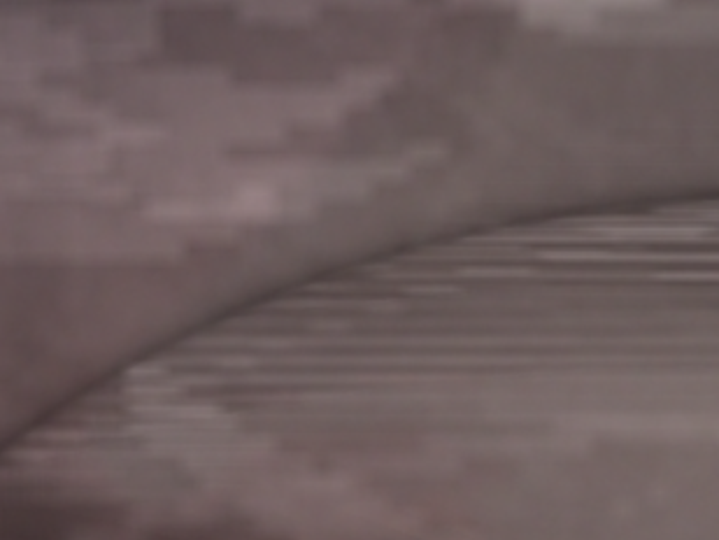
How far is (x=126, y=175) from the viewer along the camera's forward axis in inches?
9.68

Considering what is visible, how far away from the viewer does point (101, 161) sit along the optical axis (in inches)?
9.55

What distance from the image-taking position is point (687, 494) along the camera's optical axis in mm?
200

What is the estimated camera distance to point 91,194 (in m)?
0.242

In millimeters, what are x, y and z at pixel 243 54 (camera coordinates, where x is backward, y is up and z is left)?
(-257, 39, 21)

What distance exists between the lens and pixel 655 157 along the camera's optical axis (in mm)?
285

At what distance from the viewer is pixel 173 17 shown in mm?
249

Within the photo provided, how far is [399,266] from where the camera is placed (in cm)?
27.1

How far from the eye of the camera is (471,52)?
275mm

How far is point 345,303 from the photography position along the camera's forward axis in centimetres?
25.9
